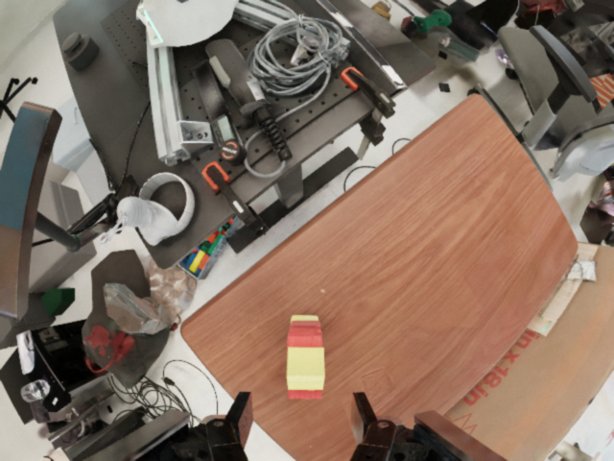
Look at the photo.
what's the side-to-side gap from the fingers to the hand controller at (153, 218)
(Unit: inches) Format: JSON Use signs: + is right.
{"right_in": -7.9}
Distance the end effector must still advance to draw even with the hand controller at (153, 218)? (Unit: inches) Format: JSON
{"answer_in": 7.1}
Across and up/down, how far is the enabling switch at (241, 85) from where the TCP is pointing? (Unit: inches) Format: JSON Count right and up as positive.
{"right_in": -3.7, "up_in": 13.4}
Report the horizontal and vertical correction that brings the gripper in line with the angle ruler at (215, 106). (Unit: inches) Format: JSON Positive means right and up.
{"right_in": -5.5, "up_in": 12.8}
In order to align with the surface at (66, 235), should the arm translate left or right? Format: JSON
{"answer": "left"}
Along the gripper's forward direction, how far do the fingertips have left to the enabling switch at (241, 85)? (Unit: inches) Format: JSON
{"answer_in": 7.6}
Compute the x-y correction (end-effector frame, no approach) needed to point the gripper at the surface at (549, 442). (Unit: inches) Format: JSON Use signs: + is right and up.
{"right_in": 11.6, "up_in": -5.7}
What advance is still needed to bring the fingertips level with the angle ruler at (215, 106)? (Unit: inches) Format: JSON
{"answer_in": 8.7}
